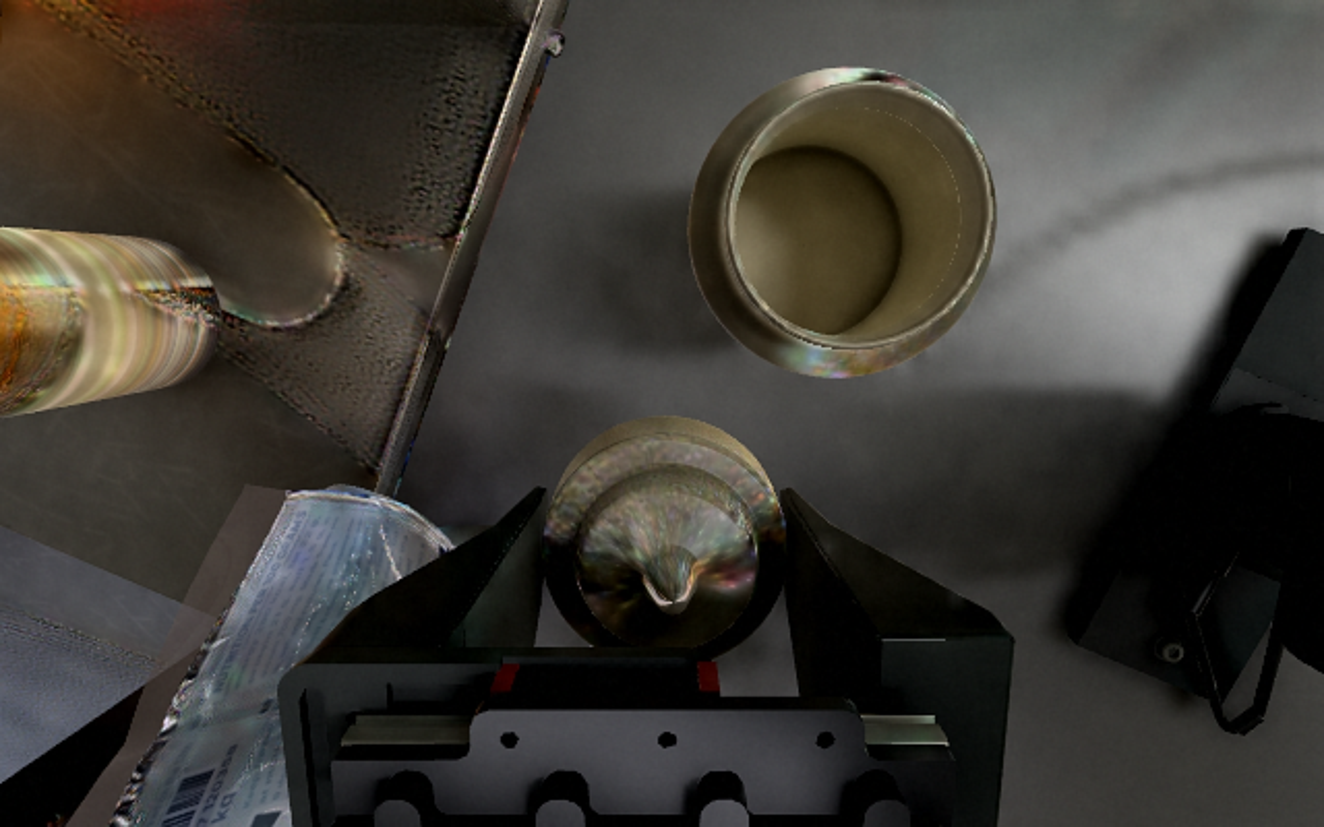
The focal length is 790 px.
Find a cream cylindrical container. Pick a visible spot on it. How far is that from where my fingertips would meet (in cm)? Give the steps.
Where the fingertips would meet: pixel (665, 540), depth ≈ 19.6 cm
Cream cylindrical container: pixel (838, 168), depth ≈ 27.3 cm
Forward = object depth − fingertip depth = 27.3 − 19.6 = 7.7 cm
Right of the fingertips ≈ 6.0 cm
Down from the fingertips ≈ -11.6 cm
Straight-line distance = √(forward² + right² + down²) = √(7.7² + 6.0² + (-11.6)²) = 15.2 cm
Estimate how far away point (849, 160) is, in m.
0.272
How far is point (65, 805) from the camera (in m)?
0.250
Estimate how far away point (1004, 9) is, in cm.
34.6
